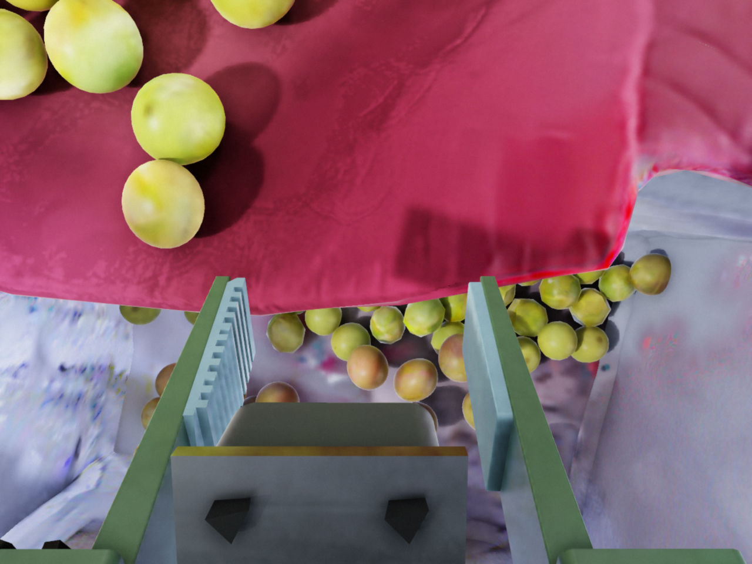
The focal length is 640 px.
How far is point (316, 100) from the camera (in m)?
0.24
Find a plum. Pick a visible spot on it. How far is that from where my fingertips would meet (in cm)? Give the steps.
Where the fingertips would meet: pixel (356, 316), depth: about 16.5 cm
Plum: pixel (168, 221), depth: about 21.9 cm
Forward = object depth - fingertip depth = 21.9 - 16.5 = 5.4 cm
Right of the fingertips: about -6.6 cm
Down from the fingertips: about -2.9 cm
Total distance = sqrt(forward^2 + right^2 + down^2) = sqrt(5.4^2 + (-6.6)^2 + (-2.9)^2) = 9.0 cm
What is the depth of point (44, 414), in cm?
45.8
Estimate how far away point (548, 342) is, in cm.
51.1
